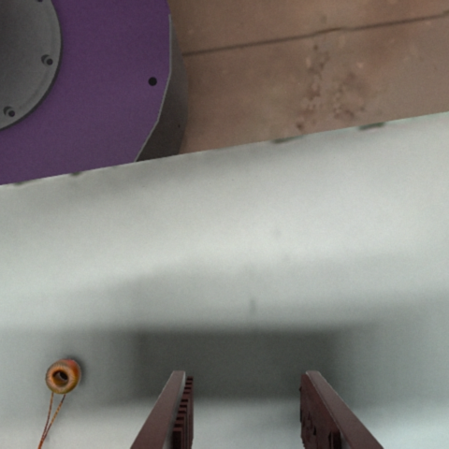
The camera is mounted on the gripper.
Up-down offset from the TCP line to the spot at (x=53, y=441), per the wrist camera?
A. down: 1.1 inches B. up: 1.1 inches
A.
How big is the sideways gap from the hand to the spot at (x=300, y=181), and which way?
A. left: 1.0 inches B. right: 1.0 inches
B.
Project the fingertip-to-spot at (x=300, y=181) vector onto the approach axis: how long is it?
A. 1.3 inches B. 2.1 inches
A.
